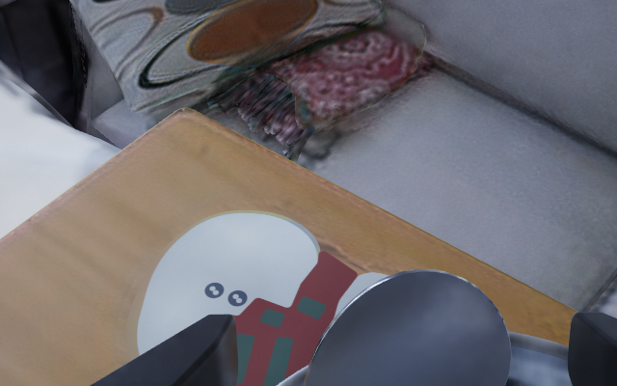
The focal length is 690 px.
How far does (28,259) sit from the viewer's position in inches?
11.29

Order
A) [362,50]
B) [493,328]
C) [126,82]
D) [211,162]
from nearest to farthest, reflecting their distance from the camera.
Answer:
[493,328]
[211,162]
[126,82]
[362,50]

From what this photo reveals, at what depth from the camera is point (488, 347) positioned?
0.111 meters

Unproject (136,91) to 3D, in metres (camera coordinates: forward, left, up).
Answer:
(1.081, 0.271, 0.160)

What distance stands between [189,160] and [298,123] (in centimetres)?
78.7

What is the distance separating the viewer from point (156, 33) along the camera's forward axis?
1.079 m

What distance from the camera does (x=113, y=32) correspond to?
1.081 m

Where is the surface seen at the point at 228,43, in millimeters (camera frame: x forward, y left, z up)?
(1113, 131, 242)

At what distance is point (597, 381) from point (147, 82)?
104.8cm

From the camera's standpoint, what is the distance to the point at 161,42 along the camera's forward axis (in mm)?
1080

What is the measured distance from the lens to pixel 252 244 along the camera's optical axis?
0.960 ft

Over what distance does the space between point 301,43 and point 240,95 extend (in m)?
0.139

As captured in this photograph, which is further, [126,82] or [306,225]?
[126,82]

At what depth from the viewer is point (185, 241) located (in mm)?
293

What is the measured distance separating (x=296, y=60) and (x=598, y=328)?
1151mm

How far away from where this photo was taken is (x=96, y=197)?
31.1 cm

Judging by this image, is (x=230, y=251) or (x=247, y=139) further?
(x=247, y=139)
